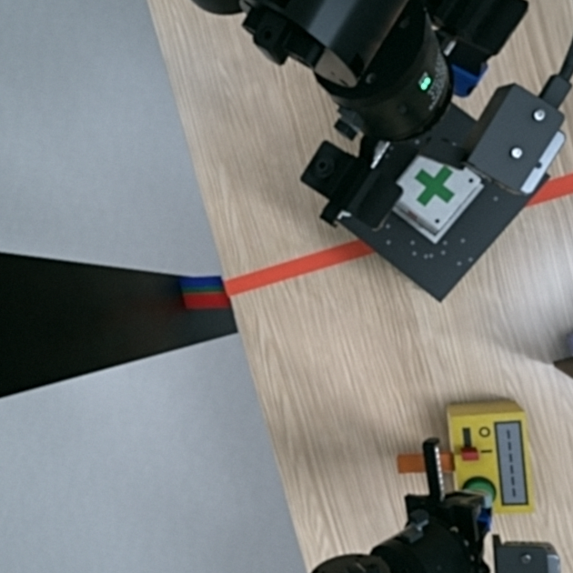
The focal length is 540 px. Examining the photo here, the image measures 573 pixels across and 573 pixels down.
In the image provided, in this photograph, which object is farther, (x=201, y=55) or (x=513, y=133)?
(x=201, y=55)

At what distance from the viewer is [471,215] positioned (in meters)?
0.452

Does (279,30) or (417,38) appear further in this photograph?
(417,38)

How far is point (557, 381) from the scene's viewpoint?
0.555m

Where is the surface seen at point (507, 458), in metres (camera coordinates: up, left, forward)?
(-0.173, -0.220, 0.523)

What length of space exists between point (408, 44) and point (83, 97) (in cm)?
142.6

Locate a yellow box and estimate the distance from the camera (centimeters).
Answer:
[500,457], 52.4 centimeters

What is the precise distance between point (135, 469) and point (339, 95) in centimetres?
146.2

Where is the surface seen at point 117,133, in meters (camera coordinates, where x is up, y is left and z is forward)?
(0.403, 0.453, 1.470)

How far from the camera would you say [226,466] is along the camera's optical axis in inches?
56.97

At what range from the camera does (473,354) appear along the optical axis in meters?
0.570

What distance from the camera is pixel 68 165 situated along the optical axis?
1.503 metres

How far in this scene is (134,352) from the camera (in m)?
0.486

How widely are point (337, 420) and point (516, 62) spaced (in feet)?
1.345

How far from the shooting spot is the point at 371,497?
1.960 ft

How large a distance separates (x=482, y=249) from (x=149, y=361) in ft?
3.905

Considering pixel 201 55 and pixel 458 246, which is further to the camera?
pixel 201 55

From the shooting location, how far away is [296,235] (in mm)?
603
